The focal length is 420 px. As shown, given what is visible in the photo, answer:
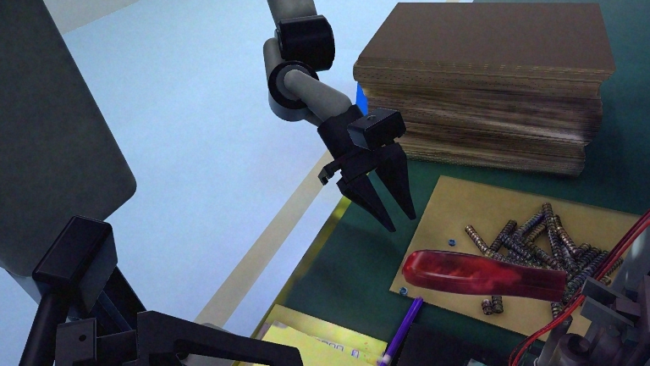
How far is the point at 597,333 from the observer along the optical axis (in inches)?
8.85

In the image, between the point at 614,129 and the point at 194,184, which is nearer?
the point at 614,129

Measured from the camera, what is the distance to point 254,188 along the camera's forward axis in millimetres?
1980

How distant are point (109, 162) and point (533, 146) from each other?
1.956ft

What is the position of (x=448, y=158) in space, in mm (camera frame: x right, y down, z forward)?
(210, -41, 716)

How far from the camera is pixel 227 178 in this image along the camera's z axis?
206.5 cm

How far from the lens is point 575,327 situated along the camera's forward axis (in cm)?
47.4

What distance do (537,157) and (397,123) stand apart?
14.86 inches

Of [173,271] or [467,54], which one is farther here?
[173,271]

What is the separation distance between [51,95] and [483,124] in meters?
0.550

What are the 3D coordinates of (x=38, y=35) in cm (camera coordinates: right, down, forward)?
(-27.2, -14.0, 39.9)

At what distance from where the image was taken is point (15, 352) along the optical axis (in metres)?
1.440

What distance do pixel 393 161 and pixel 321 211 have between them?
1361mm

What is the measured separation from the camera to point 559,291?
0.209 m

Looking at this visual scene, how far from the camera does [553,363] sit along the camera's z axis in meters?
0.249

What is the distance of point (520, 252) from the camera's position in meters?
0.543

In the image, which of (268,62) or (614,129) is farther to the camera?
(614,129)
